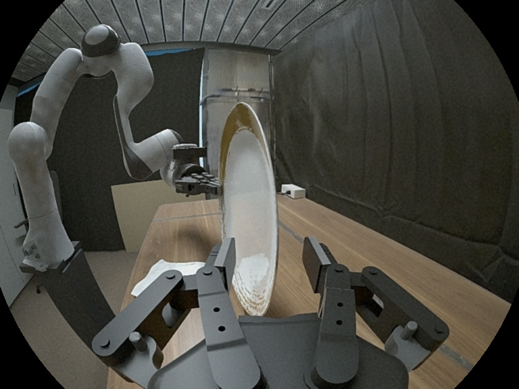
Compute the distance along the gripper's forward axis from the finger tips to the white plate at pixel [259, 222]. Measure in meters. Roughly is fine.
About 0.06 meters
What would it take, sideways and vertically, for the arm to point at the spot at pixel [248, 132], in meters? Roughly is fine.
Left 0.02 meters; up 0.09 meters
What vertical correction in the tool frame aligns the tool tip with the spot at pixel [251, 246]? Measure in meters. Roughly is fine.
Down 0.05 meters
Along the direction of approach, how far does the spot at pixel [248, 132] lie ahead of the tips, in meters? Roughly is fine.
About 0.10 meters
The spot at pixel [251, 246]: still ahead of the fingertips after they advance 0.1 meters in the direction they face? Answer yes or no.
No
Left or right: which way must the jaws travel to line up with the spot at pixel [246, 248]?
Left
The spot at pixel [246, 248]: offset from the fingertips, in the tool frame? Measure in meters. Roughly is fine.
Left 0.02 meters; down 0.06 meters; forward 0.10 meters
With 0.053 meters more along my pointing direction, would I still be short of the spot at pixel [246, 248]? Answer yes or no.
Yes
